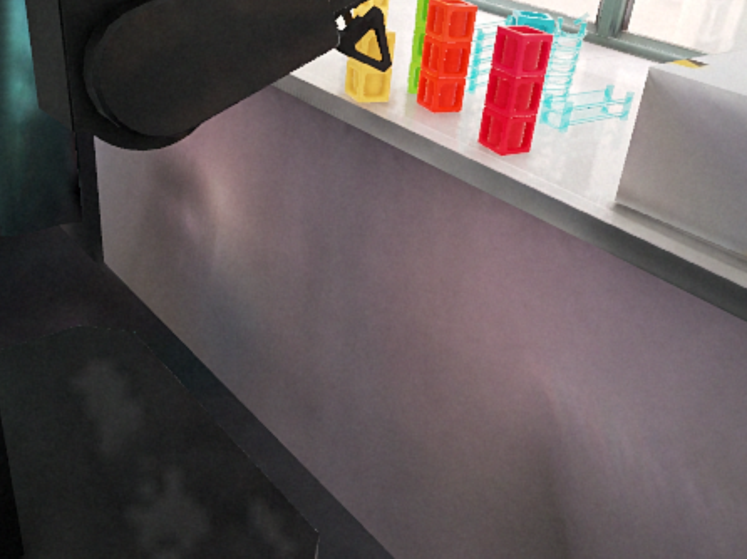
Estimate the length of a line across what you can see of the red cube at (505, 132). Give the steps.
True size ≈ 6.0 cm
Edge pixels: (479, 128), (532, 137)
Size in pixels = sqrt((532 - 479)^2 + (137 - 128)^2) = 54 px
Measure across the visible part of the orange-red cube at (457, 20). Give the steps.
True size ≈ 6.0 cm
Edge pixels: (427, 20), (475, 20)
Size in pixels = 475 - 427 = 48 px
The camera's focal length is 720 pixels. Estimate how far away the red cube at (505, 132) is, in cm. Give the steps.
Distance = focal length * true size / size in pixels = 720 * 6.0 / 54 = 80.0 cm
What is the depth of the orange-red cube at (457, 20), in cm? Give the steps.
Distance = focal length * true size / size in pixels = 720 * 6.0 / 48 = 90.0 cm
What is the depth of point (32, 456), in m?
0.882
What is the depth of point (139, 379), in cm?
103.0
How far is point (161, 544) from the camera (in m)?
0.795
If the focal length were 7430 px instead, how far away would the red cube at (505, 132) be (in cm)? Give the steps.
Distance = focal length * true size / size in pixels = 7430 * 6.0 / 54 = 825.6 cm
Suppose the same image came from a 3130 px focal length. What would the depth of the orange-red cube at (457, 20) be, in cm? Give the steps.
Distance = focal length * true size / size in pixels = 3130 * 6.0 / 48 = 391.2 cm
